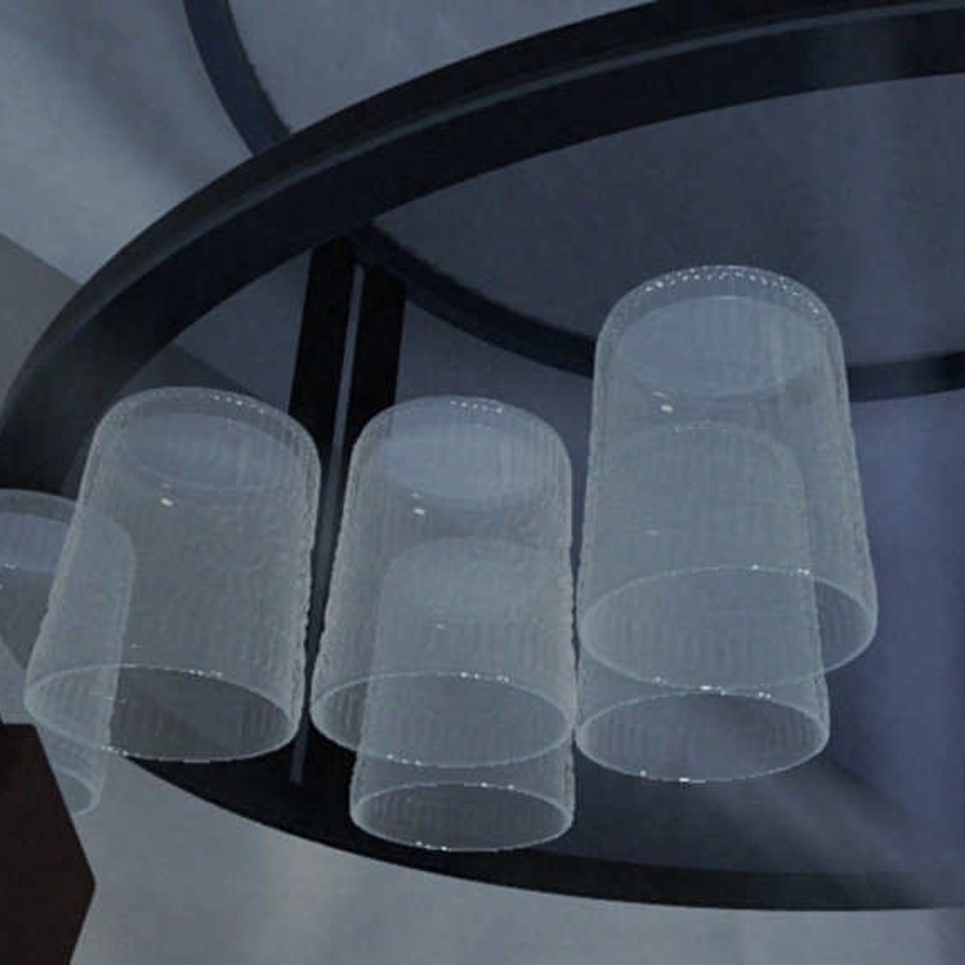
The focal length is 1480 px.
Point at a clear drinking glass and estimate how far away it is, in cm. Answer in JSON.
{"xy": [701, 461], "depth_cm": 36.9}
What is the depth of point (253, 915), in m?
1.085
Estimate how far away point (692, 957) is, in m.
1.575
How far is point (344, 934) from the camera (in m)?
1.156
